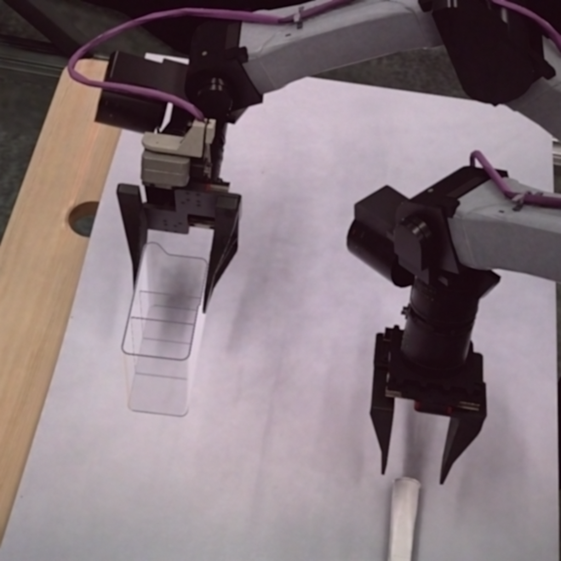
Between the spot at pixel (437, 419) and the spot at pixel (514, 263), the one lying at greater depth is the spot at pixel (437, 419).
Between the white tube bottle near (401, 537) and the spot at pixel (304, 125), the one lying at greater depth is the spot at pixel (304, 125).
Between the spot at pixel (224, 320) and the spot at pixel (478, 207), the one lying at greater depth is the spot at pixel (224, 320).
